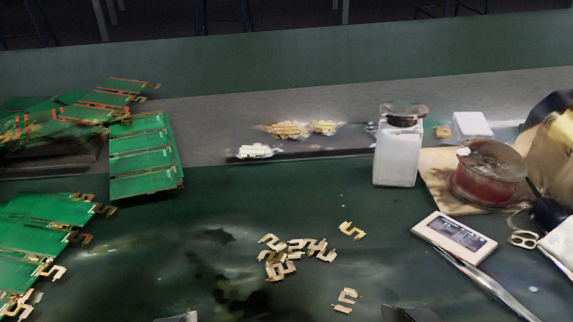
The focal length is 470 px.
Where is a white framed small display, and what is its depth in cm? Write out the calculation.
Position in the image: (442, 227)
Endpoints: (421, 221), (487, 256)
Size in the image = √((487 - 421)² + (256 - 221)²) = 75 px
Real size ≈ 7.6 cm
Depth = focal length · real size / size in the image = 470 · 7.6 / 75 = 47.6 cm
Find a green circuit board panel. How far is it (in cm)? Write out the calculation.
Position in the image: (157, 159)
Endpoints: (108, 162), (169, 150)
Size in the image = √((169 - 108)² + (162 - 150)²) = 62 px
Real size ≈ 8.0 cm
Depth = focal length · real size / size in the image = 470 · 8.0 / 62 = 60.6 cm
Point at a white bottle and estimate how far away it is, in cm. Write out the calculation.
Position in the image: (403, 162)
Endpoints: (375, 148), (419, 154)
Size in the image = √((419 - 375)² + (154 - 148)²) = 44 px
Real size ≈ 5.2 cm
Depth = focal length · real size / size in the image = 470 · 5.2 / 44 = 55.5 cm
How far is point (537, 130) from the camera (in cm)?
55.7
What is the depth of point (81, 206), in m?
0.558
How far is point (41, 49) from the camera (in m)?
1.000
